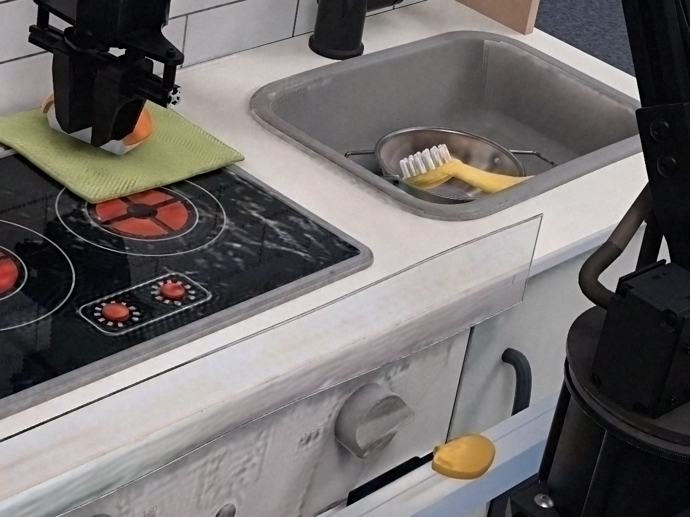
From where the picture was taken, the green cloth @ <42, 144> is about one thousand six millimetres away.
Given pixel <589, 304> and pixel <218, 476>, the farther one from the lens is pixel <589, 304>.
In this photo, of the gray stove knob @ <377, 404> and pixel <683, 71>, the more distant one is the gray stove knob @ <377, 404>.
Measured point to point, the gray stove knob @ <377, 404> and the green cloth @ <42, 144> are two hundred forty-four millimetres apart.
